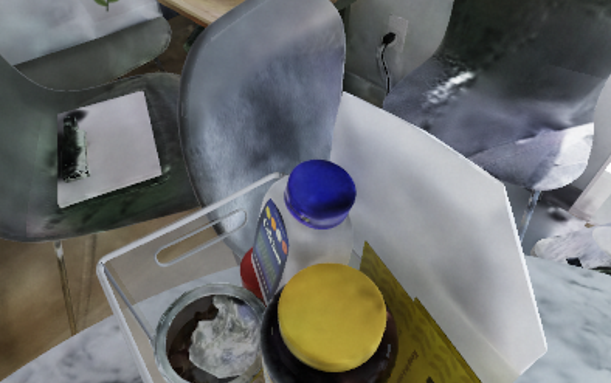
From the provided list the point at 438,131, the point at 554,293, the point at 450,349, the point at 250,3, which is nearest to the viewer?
the point at 450,349

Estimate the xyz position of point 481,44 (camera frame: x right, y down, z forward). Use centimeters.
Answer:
(45.1, -38.0, 117.2)

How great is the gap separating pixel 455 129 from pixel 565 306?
24.95 inches

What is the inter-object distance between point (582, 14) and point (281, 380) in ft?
3.82

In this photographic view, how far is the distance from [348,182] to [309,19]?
1.944 feet

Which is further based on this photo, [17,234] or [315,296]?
[17,234]

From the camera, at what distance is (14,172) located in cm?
85.8

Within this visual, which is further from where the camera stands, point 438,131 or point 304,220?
point 438,131

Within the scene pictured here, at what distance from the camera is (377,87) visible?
1700mm

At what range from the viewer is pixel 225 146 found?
0.69m

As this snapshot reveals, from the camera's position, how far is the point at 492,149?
954 mm

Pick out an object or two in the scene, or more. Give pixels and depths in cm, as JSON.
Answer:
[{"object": "tub", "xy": [220, 352], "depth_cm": 32.8}, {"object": "chair", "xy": [534, 79], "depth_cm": 111.9}]

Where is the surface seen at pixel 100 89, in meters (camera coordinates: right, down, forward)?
(-0.510, -0.252, 1.077)

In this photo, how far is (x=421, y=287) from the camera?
0.838 feet

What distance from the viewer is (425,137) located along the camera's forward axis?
0.21 m

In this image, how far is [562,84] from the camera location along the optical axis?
1096mm

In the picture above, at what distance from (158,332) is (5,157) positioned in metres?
0.75

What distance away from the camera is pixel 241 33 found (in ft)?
2.19
